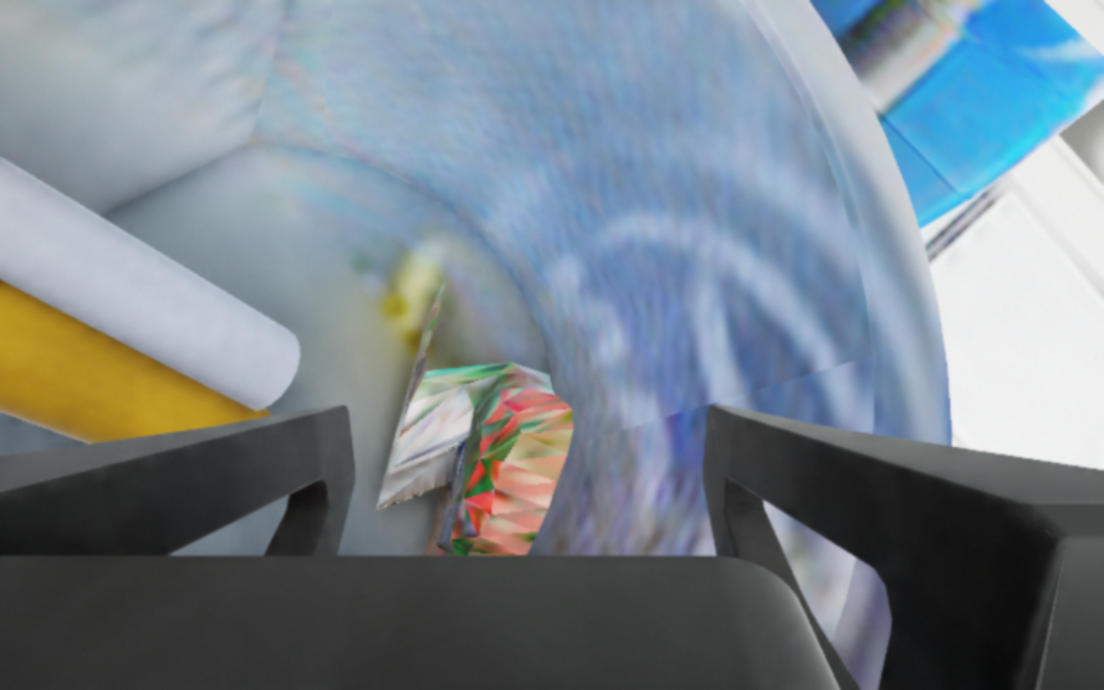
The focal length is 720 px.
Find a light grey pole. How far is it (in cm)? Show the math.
Location: (104, 279)
Endpoints: (106, 334), (156, 251)
Size in pixels = √((156 - 106)² + (334 - 251)²) = 97 px
Actual size ≈ 2.4 cm
Distance from the camera = focal length · actual size / size in pixels = 720 · 2.4 / 97 = 17.8 cm
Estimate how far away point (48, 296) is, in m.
0.159
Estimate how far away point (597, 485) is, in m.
0.254
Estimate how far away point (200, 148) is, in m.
0.279
